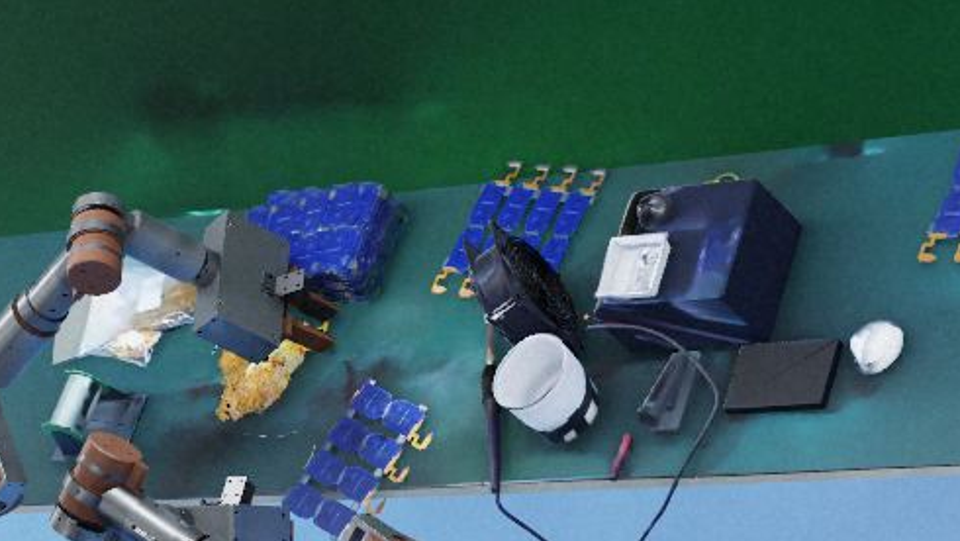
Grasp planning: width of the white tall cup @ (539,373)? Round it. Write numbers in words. Eleven centimetres.
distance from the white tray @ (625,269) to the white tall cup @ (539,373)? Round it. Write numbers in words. Fifteen centimetres.
